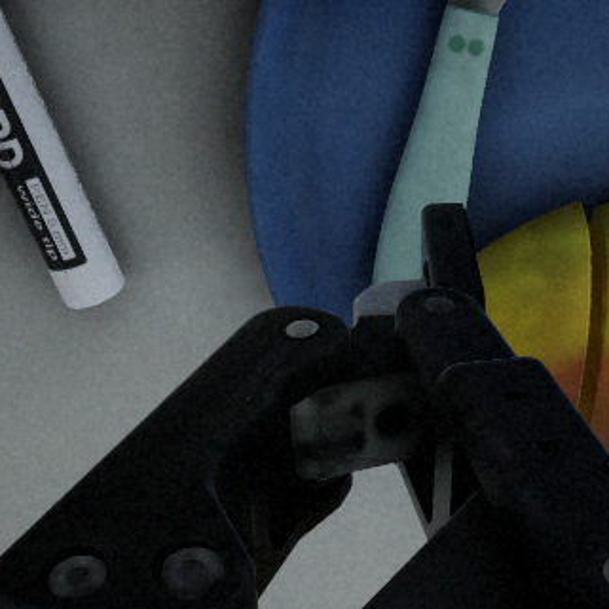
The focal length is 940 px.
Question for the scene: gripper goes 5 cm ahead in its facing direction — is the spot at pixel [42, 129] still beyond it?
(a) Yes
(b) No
(a) Yes
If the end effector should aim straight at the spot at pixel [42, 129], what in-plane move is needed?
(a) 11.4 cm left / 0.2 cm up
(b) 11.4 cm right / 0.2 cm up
(a) 11.4 cm left / 0.2 cm up
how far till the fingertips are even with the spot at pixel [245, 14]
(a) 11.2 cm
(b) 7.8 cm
(b) 7.8 cm
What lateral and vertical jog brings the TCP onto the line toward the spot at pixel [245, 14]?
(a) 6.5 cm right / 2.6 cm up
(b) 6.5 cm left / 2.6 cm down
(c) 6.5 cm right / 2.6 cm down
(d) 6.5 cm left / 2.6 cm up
(d) 6.5 cm left / 2.6 cm up
